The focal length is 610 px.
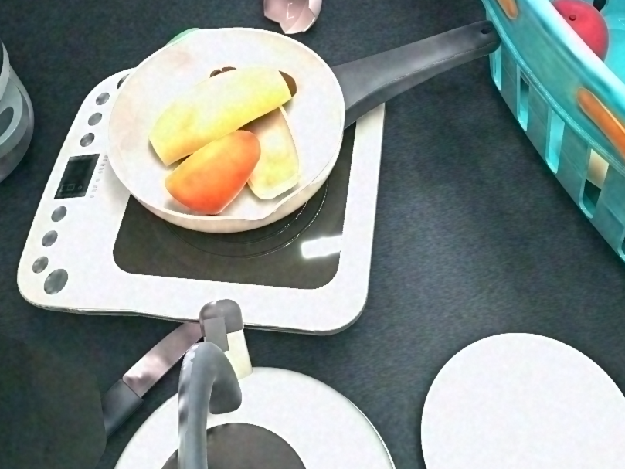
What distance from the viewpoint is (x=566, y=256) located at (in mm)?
323

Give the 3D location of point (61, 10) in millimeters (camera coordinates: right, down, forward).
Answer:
(-175, -157, 437)

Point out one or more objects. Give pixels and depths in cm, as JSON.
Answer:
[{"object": "white kettle", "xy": [341, 457], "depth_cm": 22.9}]

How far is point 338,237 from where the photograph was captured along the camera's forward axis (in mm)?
301

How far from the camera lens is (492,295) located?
317mm

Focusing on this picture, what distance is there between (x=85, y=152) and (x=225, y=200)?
4.05 inches

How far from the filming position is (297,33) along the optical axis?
412 mm

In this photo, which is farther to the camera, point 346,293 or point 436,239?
point 436,239

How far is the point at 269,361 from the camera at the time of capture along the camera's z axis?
31.0 cm

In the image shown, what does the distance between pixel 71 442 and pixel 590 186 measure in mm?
327

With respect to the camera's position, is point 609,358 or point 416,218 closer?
point 609,358

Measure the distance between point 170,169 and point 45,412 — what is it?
0.867 ft

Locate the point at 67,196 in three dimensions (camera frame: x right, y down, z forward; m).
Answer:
(-0.130, -0.020, 0.333)

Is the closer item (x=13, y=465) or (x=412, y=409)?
(x=13, y=465)

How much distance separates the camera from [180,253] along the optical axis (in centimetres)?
30.3

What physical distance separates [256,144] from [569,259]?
17.6cm

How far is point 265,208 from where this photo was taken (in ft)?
1.008

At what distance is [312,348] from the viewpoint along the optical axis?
311 millimetres
